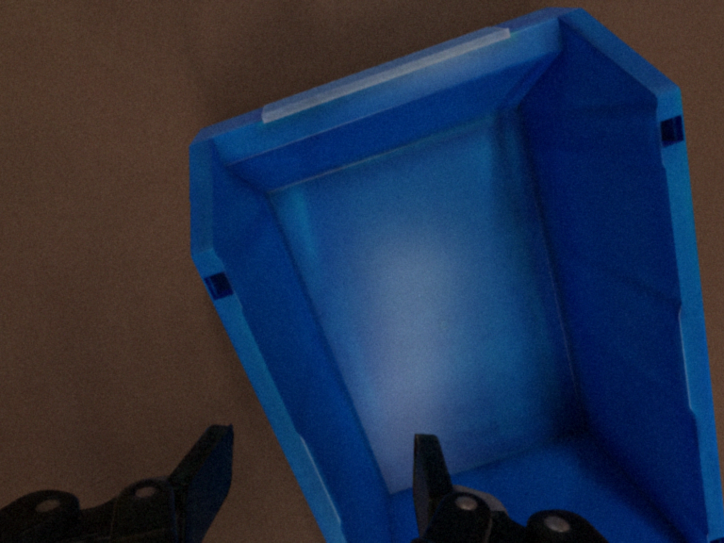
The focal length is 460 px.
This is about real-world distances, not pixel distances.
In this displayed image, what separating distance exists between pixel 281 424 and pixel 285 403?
12 millimetres

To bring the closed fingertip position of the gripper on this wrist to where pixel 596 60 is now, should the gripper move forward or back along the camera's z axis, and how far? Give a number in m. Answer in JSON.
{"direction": "forward", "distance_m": 0.091}

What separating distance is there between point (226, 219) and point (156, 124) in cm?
14.7

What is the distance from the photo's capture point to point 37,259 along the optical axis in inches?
14.64

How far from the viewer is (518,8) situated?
0.338 meters

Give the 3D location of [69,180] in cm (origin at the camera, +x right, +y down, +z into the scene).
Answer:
(-22.4, -7.0, 35.5)

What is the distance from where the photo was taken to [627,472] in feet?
1.284

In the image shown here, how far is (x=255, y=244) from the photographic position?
29.0 cm

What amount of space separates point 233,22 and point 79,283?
0.783 ft

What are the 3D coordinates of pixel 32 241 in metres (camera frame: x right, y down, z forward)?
(-0.260, -0.023, 0.367)

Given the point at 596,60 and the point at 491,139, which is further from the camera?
the point at 491,139

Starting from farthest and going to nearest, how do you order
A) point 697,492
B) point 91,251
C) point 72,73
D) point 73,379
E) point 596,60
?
point 73,379 > point 91,251 > point 72,73 > point 697,492 > point 596,60

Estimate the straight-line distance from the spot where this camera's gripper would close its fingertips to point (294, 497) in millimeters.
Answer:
347

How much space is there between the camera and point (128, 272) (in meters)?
0.380

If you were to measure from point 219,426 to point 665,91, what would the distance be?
23.9 cm

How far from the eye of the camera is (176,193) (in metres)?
0.363

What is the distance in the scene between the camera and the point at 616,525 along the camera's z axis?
359 mm

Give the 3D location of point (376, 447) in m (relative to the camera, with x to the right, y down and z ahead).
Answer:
(0.014, 0.168, 0.440)

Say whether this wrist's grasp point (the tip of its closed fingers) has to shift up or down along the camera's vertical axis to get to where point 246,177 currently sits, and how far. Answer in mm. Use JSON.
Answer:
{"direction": "up", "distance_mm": 126}

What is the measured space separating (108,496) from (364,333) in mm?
295

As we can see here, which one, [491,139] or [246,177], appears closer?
[246,177]

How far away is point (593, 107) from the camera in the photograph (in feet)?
0.862

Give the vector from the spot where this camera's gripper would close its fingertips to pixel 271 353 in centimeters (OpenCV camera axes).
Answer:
(-3.9, -1.7, 10.1)

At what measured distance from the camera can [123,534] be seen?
0.091 m

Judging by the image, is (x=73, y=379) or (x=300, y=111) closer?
(x=300, y=111)

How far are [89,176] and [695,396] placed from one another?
1.434ft

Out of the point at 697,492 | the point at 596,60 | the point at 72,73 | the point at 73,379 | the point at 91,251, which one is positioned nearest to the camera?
the point at 596,60
